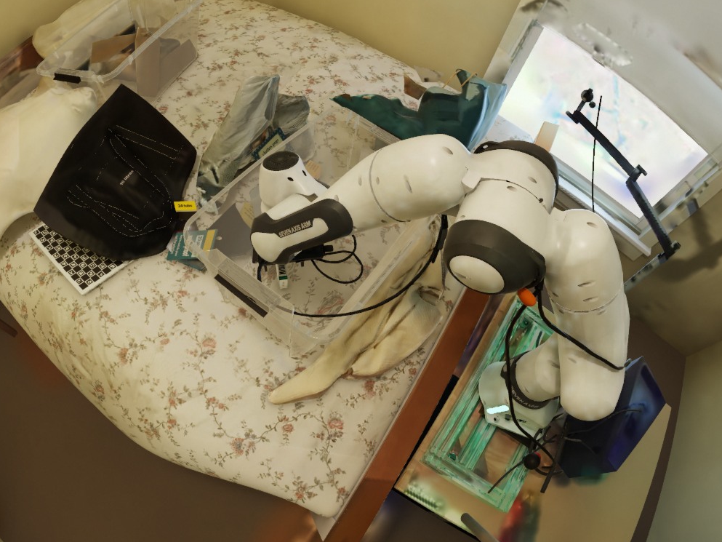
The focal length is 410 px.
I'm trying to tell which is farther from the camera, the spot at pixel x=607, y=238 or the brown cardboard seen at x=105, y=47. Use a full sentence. Between the brown cardboard seen at x=105, y=47 and the spot at pixel x=607, y=238, the one that lies farther from the camera is the brown cardboard seen at x=105, y=47.
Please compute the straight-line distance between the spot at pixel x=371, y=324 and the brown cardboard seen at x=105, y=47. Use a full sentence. Measured point to point, the spot at pixel x=371, y=324 and the brown cardboard seen at x=105, y=47 are 1213 millimeters apart.
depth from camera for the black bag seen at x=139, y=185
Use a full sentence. The camera sees the black bag seen at x=139, y=185 at a depth of 976 millimeters.
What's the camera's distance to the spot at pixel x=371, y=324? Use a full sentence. The spot at pixel x=371, y=324 has a depth from the camera of 963 millimeters.
